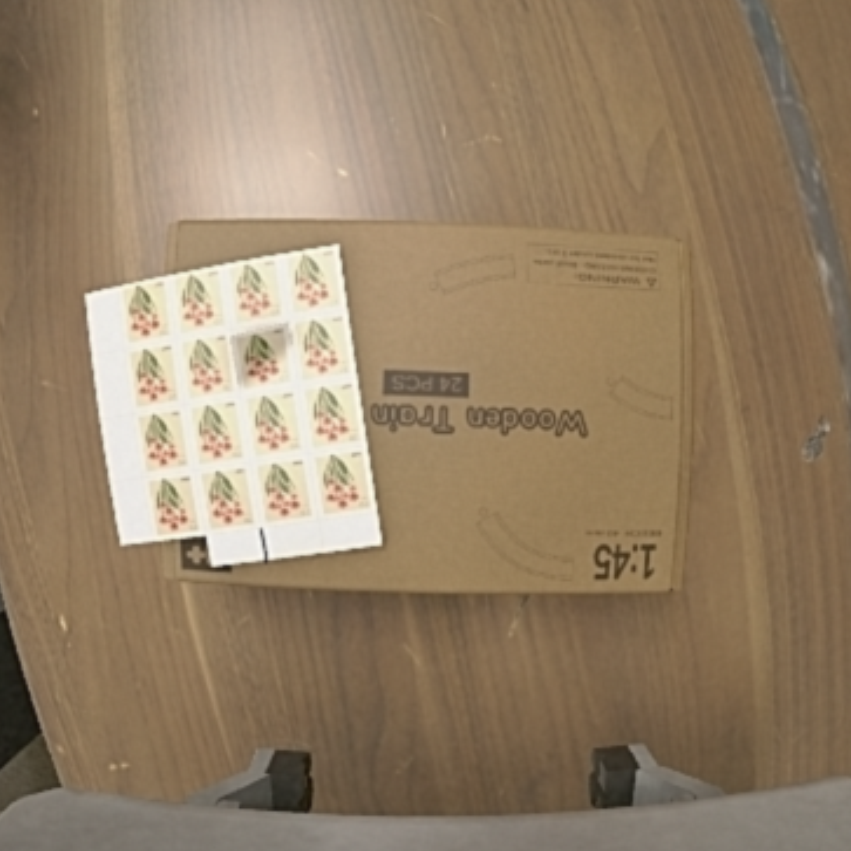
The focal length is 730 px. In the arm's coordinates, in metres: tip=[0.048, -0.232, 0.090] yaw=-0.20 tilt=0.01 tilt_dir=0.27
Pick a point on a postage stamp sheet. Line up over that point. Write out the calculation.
Postage stamp sheet: at (308, 465)
Where the gripper would land: (437, 616)
Error right in the image ≈ -0.050 m
Error up in the image ≈ 0.080 m
Image right, in the arm's axes = (cos(yaw), sin(yaw)) = (cos(-0.20), sin(-0.20)) = (0.980, -0.199)
Image up, in the arm's axes = (-sin(yaw), cos(yaw)) = (0.199, 0.980)
Move = error right × image right + error up × image up = -0.050 × (0.980, -0.199) + 0.080 × (0.199, 0.980) = (-0.033, 0.088) m
Target = tip + move = (0.048, -0.232) + (-0.033, 0.088) = (0.015, -0.144) m
Distance to move = √((-0.033)² + 0.088²) = 0.094 m
Lined up before the move (within 0.02 m)? 0.094 ≥ 0.02, so no
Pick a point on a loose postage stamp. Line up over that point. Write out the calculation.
Loose postage stamp: at (259, 355)
Where the gripper would land: (437, 616)
Error right in the image ≈ -0.067 m
Error up in the image ≈ 0.120 m
Image right, in the arm's axes = (cos(yaw), sin(yaw)) = (cos(-0.20), sin(-0.20)) = (0.980, -0.199)
Image up, in the arm's axes = (-sin(yaw), cos(yaw)) = (0.199, 0.980)
Move = error right × image right + error up × image up = -0.067 × (0.980, -0.199) + 0.120 × (0.199, 0.980) = (-0.042, 0.131) m
Target = tip + move = (0.048, -0.232) + (-0.042, 0.131) = (0.006, -0.101) m
Distance to move = √((-0.042)² + 0.131²) = 0.138 m
Lined up before the move (within 0.02 m)? 0.138 ≥ 0.02, so no
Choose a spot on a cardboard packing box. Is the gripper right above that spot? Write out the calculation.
Cardboard packing box: at (519, 486)
Where the gripper would land: (437, 616)
Error right in the image ≈ 0.028 m
Error up in the image ≈ 0.072 m
Image right, in the arm's axes = (cos(yaw), sin(yaw)) = (cos(-0.20), sin(-0.20)) = (0.980, -0.199)
Image up, in the arm's axes = (-sin(yaw), cos(yaw)) = (0.199, 0.980)
Move = error right × image right + error up × image up = 0.028 × (0.980, -0.199) + 0.072 × (0.199, 0.980) = (0.042, 0.065) m
Target = tip + move = (0.048, -0.232) + (0.042, 0.065) = (0.090, -0.167) m
Distance to move = √(0.042² + 0.065²) = 0.077 m
Lined up (within 0.02 m)? 0.077 ≥ 0.02, so no
